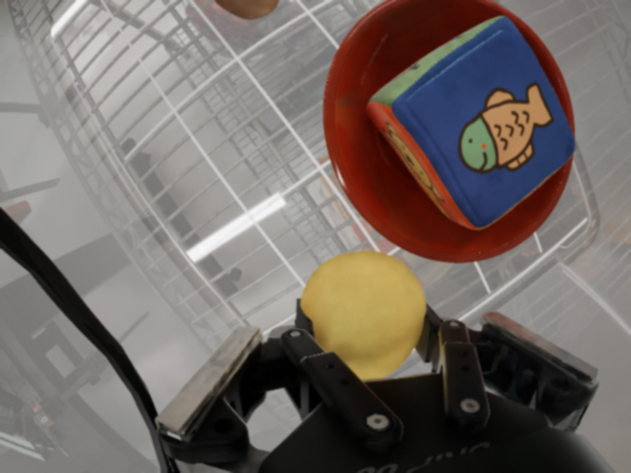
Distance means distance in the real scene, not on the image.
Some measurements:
Q1. How distant is the spot at pixel (x=455, y=42) from the spot at pixel (x=338, y=103)?
A1. 68 millimeters.

Q2. Please estimate how far the spot at pixel (x=453, y=90) lies from the spot at pixel (x=462, y=105).
A2. 8 millimeters.

Q3. In this image, is the spot at pixel (x=416, y=348) over 60 millimeters away from the camera? Write 1 for yes and 0 for no.
A3. 1

Q4. The spot at pixel (x=338, y=103) — depth?
A4. 155 millimeters.

Q5. Can you tell how far the spot at pixel (x=453, y=90) is from the camera?
A5. 111 millimeters.

Q6. Let me check the distance from the spot at pixel (x=546, y=206) to the spot at pixel (x=497, y=213).
A6. 67 millimeters.

